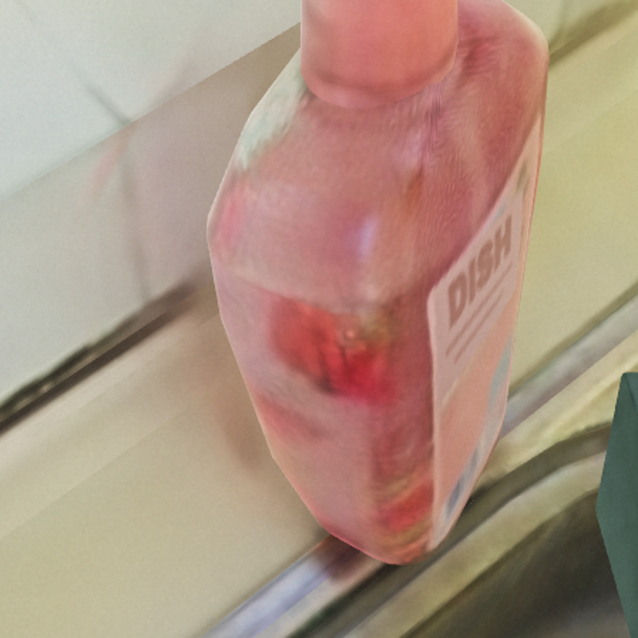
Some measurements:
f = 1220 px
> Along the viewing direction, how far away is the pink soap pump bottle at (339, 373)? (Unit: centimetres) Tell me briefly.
30.6 cm or so.
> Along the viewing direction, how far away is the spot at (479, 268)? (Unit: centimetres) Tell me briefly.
32.5 cm or so.
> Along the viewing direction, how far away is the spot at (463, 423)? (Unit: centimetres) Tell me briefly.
37.8 cm or so.
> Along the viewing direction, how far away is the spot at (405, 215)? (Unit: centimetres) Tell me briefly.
27.9 cm or so.
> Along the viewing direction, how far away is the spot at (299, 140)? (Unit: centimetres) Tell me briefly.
28.3 cm or so.
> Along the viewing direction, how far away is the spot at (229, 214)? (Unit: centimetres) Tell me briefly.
29.4 cm or so.
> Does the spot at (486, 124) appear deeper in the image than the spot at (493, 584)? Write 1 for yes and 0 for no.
0
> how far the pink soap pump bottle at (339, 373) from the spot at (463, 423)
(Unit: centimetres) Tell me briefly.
8.5 cm
